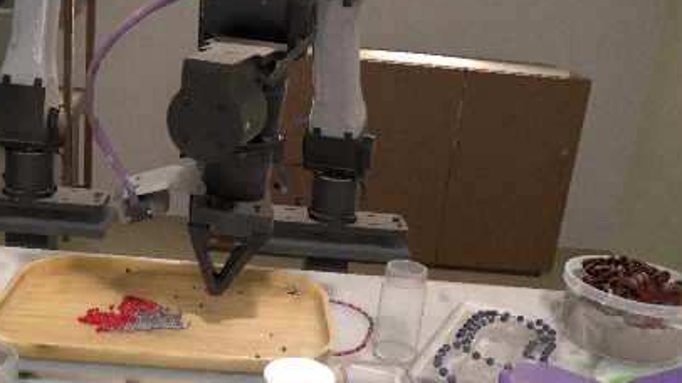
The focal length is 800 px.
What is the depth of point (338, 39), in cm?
87.8
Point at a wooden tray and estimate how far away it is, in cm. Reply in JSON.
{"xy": [34, 306], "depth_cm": 75.9}
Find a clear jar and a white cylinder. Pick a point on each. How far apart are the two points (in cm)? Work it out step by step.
Clear jar: pixel (402, 288), depth: about 75.1 cm
White cylinder: pixel (288, 380), depth: about 53.7 cm
Offset across the image: about 11.9 cm
Depth offset = 75.1 - 53.7 = 21.4 cm
Distance = sqrt(offset across the image^2 + depth offset^2) = sqrt(11.9^2 + 21.4^2) = 24.5 cm
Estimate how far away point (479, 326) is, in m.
0.832
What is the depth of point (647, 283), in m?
0.840
